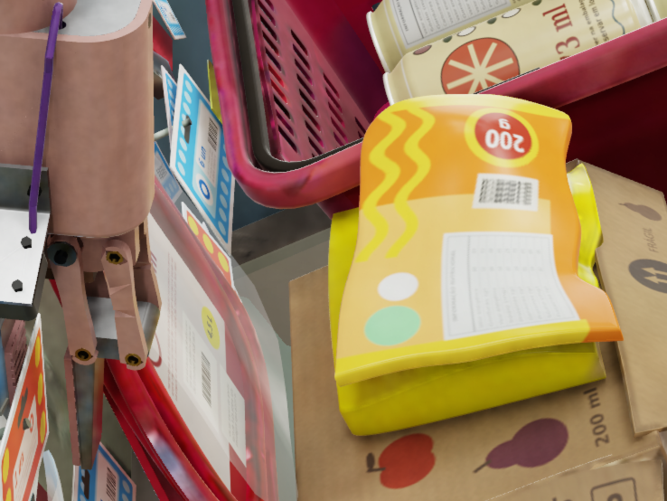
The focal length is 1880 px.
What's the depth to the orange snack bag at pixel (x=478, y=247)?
Approximately 886 mm.
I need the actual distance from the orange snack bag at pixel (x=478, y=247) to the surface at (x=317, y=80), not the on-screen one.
Approximately 339 mm.
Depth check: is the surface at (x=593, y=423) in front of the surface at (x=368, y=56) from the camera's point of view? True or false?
True.
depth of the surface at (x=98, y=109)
Approximately 602 mm.
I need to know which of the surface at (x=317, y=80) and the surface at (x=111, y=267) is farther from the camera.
The surface at (x=317, y=80).
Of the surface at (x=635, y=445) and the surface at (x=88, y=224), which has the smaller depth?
The surface at (x=88, y=224).
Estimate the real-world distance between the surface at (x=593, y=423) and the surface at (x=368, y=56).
Approximately 486 mm.
